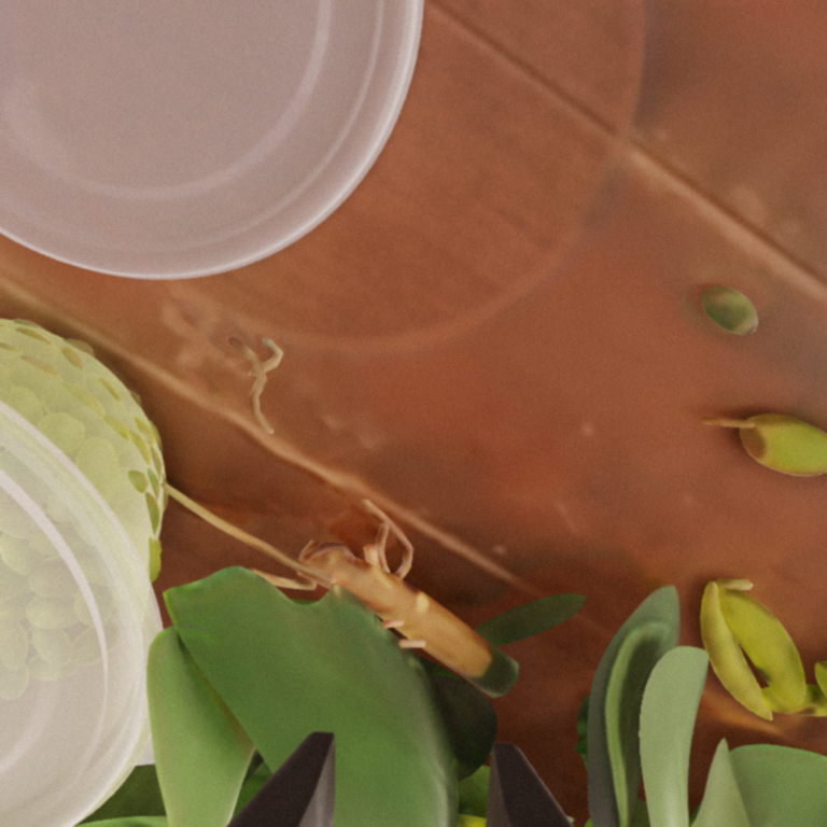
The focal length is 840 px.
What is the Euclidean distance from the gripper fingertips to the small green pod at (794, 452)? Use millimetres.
137mm
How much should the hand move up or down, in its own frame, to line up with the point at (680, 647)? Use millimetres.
Down 41mm
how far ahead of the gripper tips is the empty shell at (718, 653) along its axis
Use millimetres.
109mm
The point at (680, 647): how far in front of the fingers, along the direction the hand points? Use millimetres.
88mm
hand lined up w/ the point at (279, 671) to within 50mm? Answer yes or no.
Yes
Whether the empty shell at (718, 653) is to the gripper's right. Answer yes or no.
Yes
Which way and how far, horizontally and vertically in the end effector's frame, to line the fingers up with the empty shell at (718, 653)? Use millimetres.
Right 79mm and down 57mm
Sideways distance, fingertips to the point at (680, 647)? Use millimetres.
Right 61mm
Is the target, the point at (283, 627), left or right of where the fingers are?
Left
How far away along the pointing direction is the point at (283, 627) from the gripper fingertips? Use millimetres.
47mm
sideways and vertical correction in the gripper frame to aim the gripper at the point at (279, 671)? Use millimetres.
Left 25mm and down 11mm
